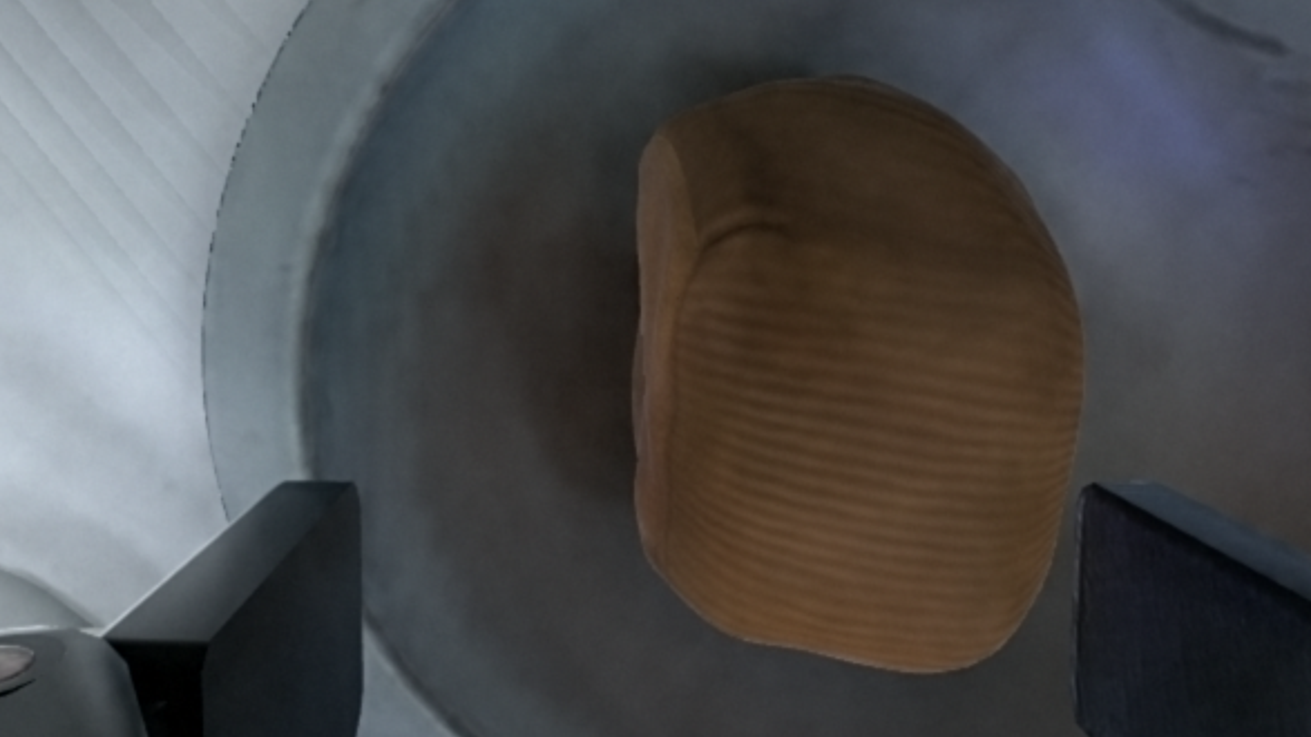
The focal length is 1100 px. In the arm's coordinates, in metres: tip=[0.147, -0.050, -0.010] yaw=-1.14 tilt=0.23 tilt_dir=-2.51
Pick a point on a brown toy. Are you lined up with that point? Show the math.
Brown toy: at (927, 304)
Where the gripper would land: (662, 410)
Error right in the image: about 0.031 m
Error up in the image: about 0.014 m
Image right, in the arm's axes = (cos(yaw), sin(yaw)) = (cos(-1.14), sin(-1.14)) = (0.418, -0.909)
Image up, in the arm's axes = (-sin(yaw), cos(yaw)) = (0.909, 0.418)
Move = error right * image right + error up * image up = 0.031 * (0.418, -0.909) + 0.014 * (0.909, 0.418) = (0.026, -0.022) m
Goal = tip + move = (0.147, -0.050) + (0.026, -0.022) = (0.173, -0.072) m
Distance to move = sqrt(0.026^2 + (-0.022)^2) = 0.034 m
Lined up (within 0.02 m)? 0.034 >= 0.02, so no
